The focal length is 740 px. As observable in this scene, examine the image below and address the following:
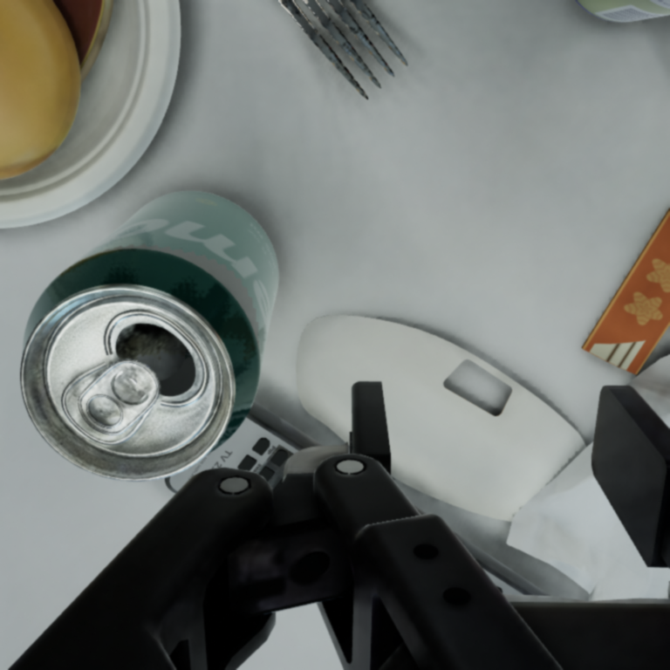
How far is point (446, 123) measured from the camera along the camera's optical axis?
28.6 centimetres

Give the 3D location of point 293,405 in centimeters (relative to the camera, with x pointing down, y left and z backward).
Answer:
(3.1, 1.8, -32.3)

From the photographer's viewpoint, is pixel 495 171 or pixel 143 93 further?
pixel 495 171

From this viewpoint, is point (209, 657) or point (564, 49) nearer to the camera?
point (209, 657)

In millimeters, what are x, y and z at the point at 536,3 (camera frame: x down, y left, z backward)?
(-122, -74, -273)

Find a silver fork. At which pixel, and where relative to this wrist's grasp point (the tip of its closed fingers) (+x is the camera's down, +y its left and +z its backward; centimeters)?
[303, 23], offset (-13.3, 4.6, -10.1)

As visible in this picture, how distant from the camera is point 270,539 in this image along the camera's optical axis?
0.114 metres

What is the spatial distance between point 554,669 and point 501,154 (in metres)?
0.244

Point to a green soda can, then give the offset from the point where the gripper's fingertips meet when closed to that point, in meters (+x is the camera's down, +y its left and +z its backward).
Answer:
[158,371], offset (-0.009, 0.082, -0.030)

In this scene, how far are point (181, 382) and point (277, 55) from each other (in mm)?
127

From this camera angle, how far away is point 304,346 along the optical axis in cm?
31.4

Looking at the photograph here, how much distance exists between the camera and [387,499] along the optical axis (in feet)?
0.365

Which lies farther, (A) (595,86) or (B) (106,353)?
(A) (595,86)

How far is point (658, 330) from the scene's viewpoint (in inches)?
12.30

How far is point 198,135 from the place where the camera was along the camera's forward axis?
0.285 m

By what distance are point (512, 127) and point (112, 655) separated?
0.254 meters

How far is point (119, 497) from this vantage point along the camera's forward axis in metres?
0.337

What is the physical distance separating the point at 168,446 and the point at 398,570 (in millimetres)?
120

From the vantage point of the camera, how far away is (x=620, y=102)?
285 mm
